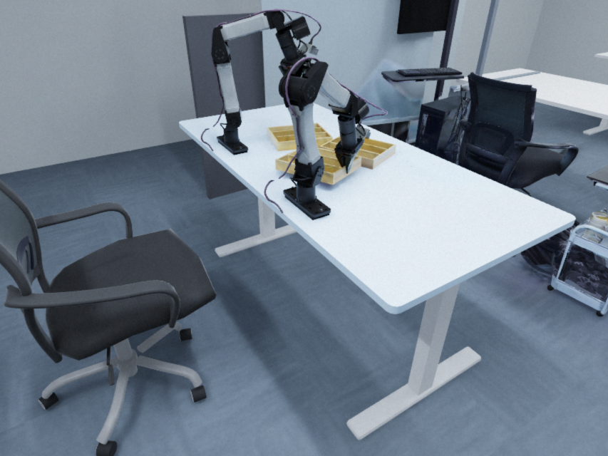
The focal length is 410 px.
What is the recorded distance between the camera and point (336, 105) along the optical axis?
127.7cm

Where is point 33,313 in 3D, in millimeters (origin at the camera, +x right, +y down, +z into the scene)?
(-749, 236, 1134)

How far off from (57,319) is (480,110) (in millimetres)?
2269

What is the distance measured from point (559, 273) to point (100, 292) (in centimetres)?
209.3

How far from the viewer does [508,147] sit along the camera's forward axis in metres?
2.193

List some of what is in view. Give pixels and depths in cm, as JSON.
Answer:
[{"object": "office chair", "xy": [503, 127], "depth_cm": 219.2}, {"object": "keyboard", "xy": [415, 73], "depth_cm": 281.7}]

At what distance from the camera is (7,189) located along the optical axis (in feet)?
4.185

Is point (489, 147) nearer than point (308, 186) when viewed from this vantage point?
No

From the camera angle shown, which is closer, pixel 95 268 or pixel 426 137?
pixel 95 268

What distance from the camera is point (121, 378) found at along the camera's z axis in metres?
1.527

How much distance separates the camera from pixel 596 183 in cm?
179.8

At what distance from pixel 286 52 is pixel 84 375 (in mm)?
1464

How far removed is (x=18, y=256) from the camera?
3.950ft

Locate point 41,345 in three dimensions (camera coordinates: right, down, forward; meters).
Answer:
(-0.780, 0.348, 1.217)

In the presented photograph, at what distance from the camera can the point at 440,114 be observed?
2.930m

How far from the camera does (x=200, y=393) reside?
1573 mm

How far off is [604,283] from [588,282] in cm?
7.2

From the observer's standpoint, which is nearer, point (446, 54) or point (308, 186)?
point (308, 186)
